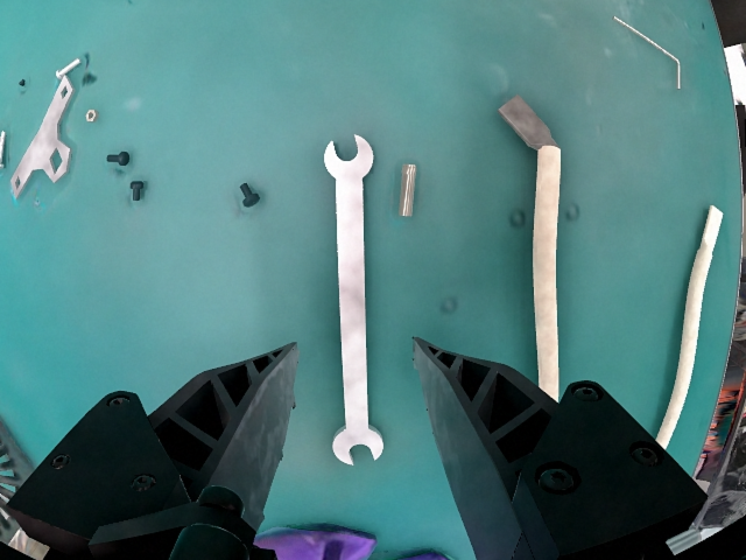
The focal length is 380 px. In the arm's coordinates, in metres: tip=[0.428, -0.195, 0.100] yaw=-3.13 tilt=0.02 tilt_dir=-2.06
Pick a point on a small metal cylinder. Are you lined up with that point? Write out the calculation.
Small metal cylinder: at (406, 175)
Going straight down, the gripper lands at: (356, 335)
Gap right in the picture ≈ 0.020 m
Gap up in the picture ≈ 0.060 m
Picture right, in the arm's axes = (cos(yaw), sin(yaw)) = (cos(-3.13), sin(-3.13)) = (-1.000, -0.012)
Picture up, in the arm's axes = (-sin(yaw), cos(yaw)) = (0.012, -1.000)
Move = gap right × picture right + gap up × picture up = 0.020 × (-1.000, -0.012) + 0.060 × (0.012, -1.000) = (-0.019, -0.060) m
Goal = tip + move = (0.428, -0.195) + (-0.019, -0.060) = (0.409, -0.255) m
Length of the move = √((-0.019)² + (-0.060)²) = 0.063 m
Lined up (within 0.02 m)? 0.063 ≥ 0.02, so no
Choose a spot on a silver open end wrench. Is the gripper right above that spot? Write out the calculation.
Silver open end wrench: at (356, 393)
Going straight down, the gripper lands at: (356, 335)
Gap right in the picture ≈ -0.001 m
Gap up in the picture ≈ -0.026 m
Picture right, in the arm's axes = (cos(yaw), sin(yaw)) = (cos(-3.13), sin(-3.13)) = (-1.000, -0.012)
Picture up, in the arm's axes = (-sin(yaw), cos(yaw)) = (0.012, -1.000)
Move = gap right × picture right + gap up × picture up = -0.001 × (-1.000, -0.012) + (-0.026) × (0.012, -1.000) = (0.001, 0.026) m
Goal = tip + move = (0.428, -0.195) + (0.001, 0.026) = (0.429, -0.169) m
Length of the move = √(0.001² + 0.026²) = 0.026 m
Lined up (within 0.02 m)? 0.026 ≥ 0.02, so no
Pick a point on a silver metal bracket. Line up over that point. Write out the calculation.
Silver metal bracket: at (50, 137)
Going straight down, the gripper lands at: (356, 335)
Gap right in the picture ≈ -0.135 m
Gap up in the picture ≈ 0.092 m
Picture right, in the arm's axes = (cos(yaw), sin(yaw)) = (cos(-3.13), sin(-3.13)) = (-1.000, -0.012)
Picture up, in the arm's axes = (-sin(yaw), cos(yaw)) = (0.012, -1.000)
Move = gap right × picture right + gap up × picture up = -0.135 × (-1.000, -0.012) + 0.092 × (0.012, -1.000) = (0.136, -0.090) m
Goal = tip + move = (0.428, -0.195) + (0.136, -0.090) = (0.564, -0.285) m
Length of the move = √(0.136² + (-0.090)²) = 0.163 m
Lined up before the move (within 0.02 m)? 0.163 ≥ 0.02, so no
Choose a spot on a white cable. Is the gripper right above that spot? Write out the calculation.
White cable: at (703, 258)
Going straight down, the gripper lands at: (356, 335)
Gap right in the picture ≈ 0.175 m
Gap up in the picture ≈ 0.028 m
Picture right, in the arm's axes = (cos(yaw), sin(yaw)) = (cos(-3.13), sin(-3.13)) = (-1.000, -0.012)
Picture up, in the arm's axes = (-sin(yaw), cos(yaw)) = (0.012, -1.000)
Move = gap right × picture right + gap up × picture up = 0.175 × (-1.000, -0.012) + 0.028 × (0.012, -1.000) = (-0.175, -0.030) m
Goal = tip + move = (0.428, -0.195) + (-0.175, -0.030) = (0.253, -0.225) m
Length of the move = √((-0.175)² + (-0.030)²) = 0.178 m
Lined up (within 0.02 m)? 0.178 ≥ 0.02, so no
